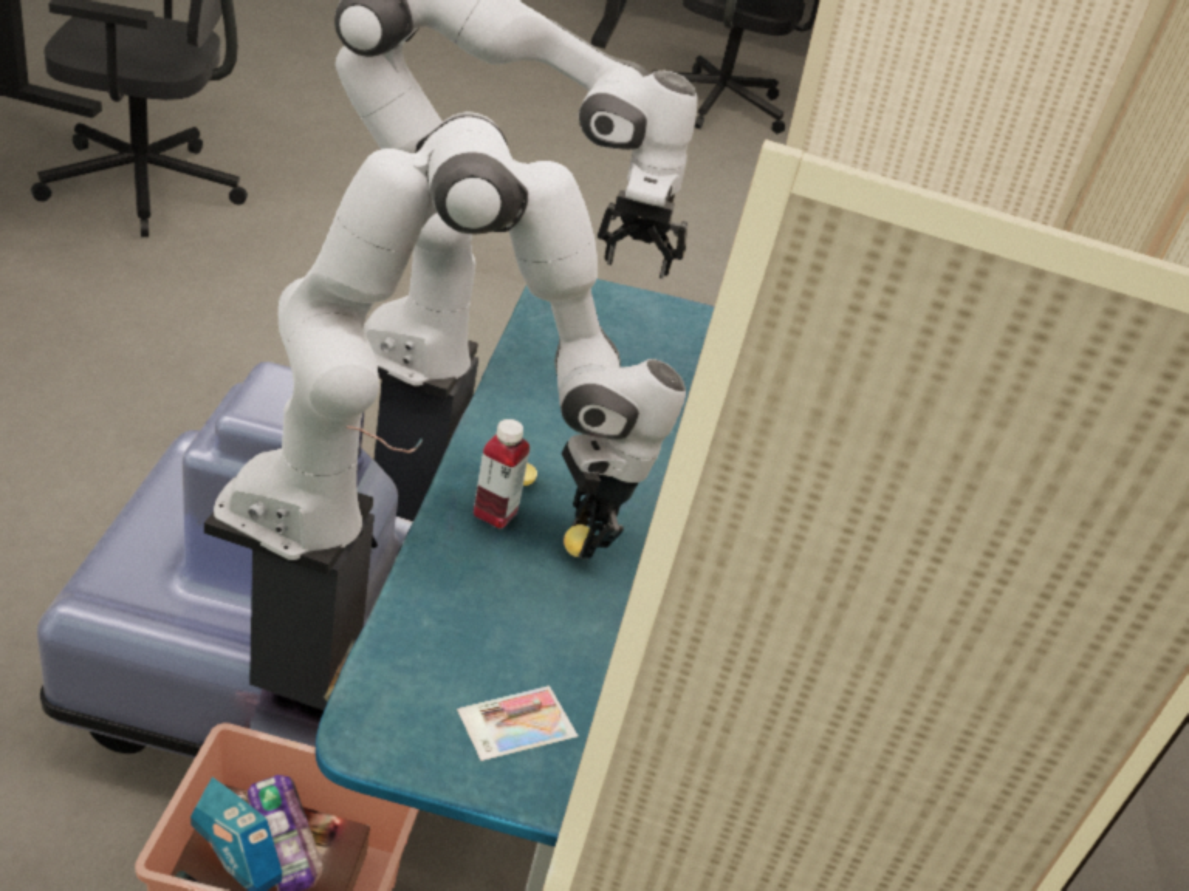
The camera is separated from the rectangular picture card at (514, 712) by 5.8 ft.
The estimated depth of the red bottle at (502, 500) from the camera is 6.6 ft.
